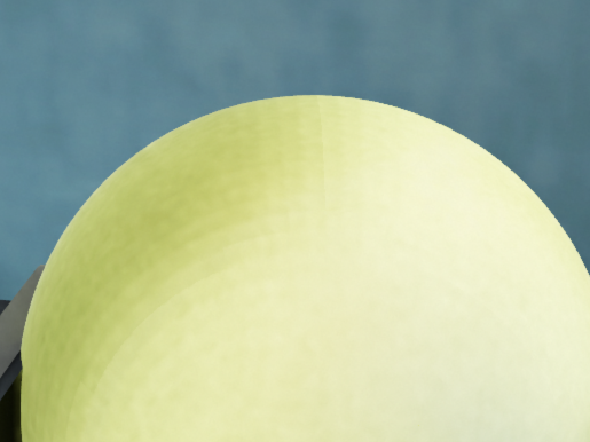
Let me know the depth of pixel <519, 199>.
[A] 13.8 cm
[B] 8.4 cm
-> A
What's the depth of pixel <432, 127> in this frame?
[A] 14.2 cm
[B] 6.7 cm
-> A
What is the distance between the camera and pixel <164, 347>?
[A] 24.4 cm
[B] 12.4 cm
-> B
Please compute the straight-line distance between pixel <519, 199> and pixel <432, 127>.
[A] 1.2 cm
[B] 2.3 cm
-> A
